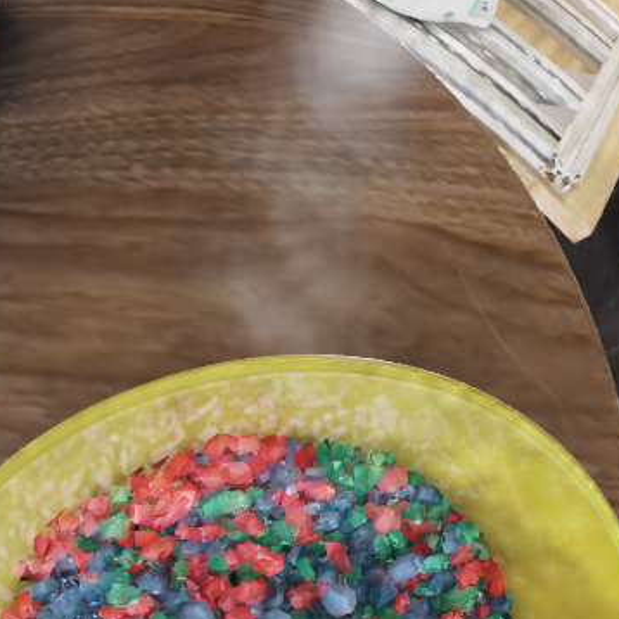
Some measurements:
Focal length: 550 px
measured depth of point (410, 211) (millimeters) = 186
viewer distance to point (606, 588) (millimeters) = 106
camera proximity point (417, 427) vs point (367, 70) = point (417, 427)
